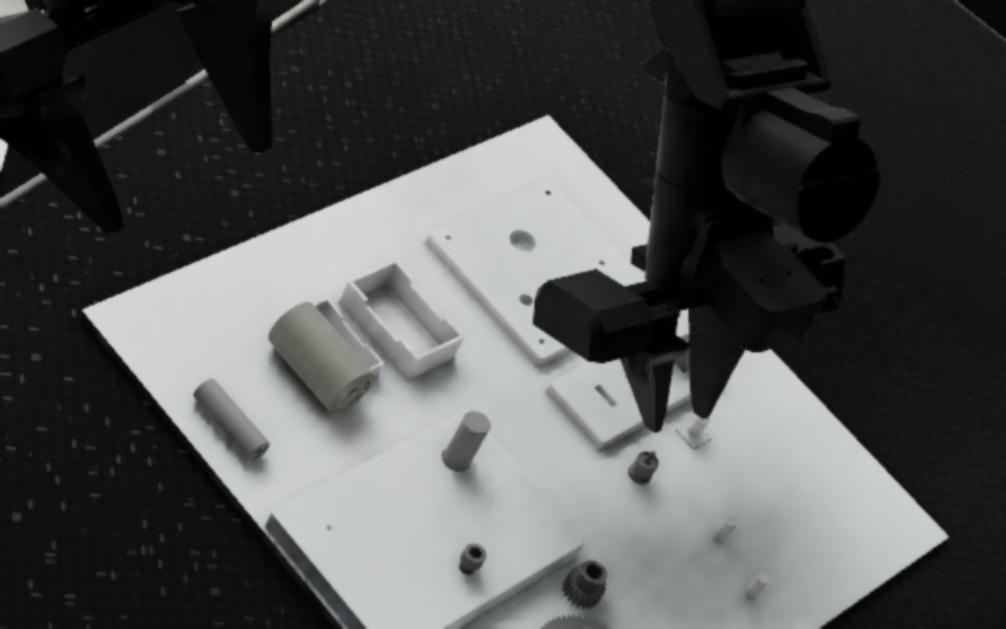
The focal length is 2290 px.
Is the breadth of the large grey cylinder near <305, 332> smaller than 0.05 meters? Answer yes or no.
Yes.
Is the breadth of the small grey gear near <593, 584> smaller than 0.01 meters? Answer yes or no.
No.
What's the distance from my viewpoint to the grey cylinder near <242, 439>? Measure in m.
1.25 meters.
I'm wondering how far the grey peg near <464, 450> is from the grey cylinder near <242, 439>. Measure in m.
Estimated: 0.12 meters.
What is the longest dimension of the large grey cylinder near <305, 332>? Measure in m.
Maybe 0.07 meters.
